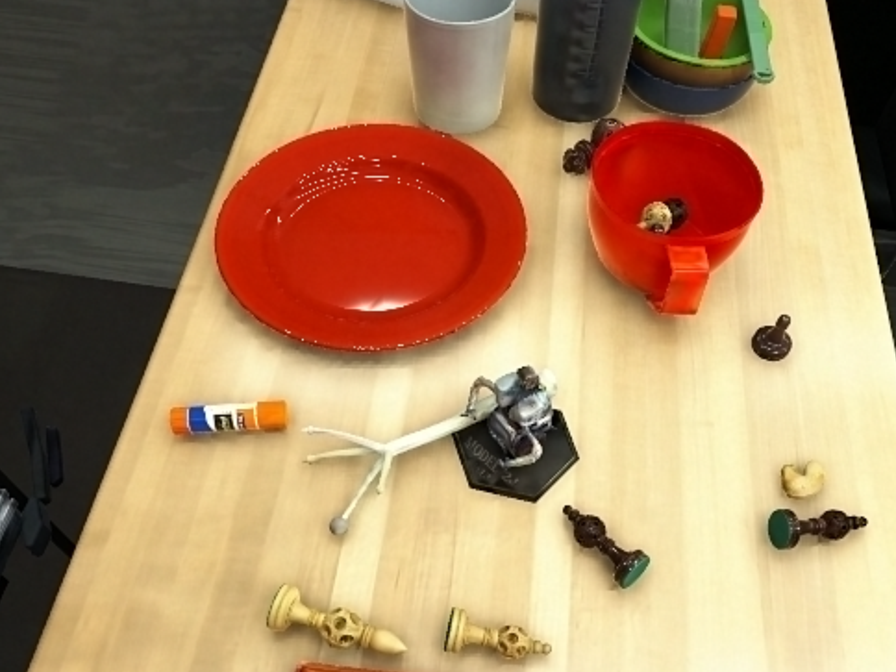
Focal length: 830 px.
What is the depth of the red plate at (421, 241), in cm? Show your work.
Physical size ~ 25.7 cm
Edge pixels: (214, 237), (527, 237)
Size in the image = 527 - 214 = 313 px
Distance = focal length * physical size / size in the image = 830 * 25.7 / 313 = 68.2 cm
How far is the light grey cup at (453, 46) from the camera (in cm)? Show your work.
Physical size ~ 9.0 cm
Edge pixels: (407, 46), (509, 46)
Size in the image = 509 - 407 = 102 px
Distance = focal length * physical size / size in the image = 830 * 9.0 / 102 = 73.2 cm
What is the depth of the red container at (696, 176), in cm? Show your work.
Physical size ~ 14.6 cm
Edge pixels: (616, 277), (711, 129)
Size in the image = sqrt((711 - 616)**2 + (277 - 129)**2) = 176 px
Distance = focal length * physical size / size in the image = 830 * 14.6 / 176 = 68.9 cm
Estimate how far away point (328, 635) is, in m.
0.514
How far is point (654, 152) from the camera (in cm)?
71.4
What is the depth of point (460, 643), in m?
0.511
